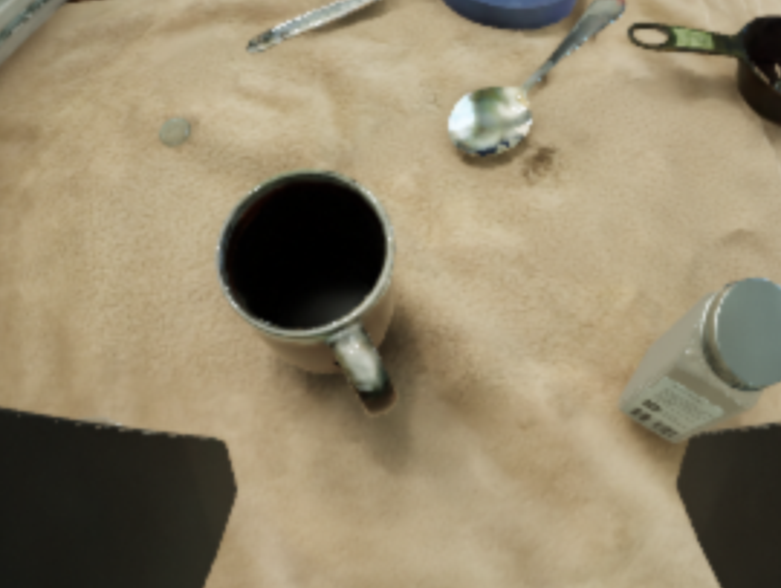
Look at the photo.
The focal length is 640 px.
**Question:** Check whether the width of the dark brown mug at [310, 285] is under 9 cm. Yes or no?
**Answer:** yes

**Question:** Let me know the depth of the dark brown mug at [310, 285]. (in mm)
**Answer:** 330 mm

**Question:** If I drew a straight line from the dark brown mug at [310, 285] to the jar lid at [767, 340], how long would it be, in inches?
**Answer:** 8.7 in

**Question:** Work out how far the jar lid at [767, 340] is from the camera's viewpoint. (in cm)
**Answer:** 21.5 cm

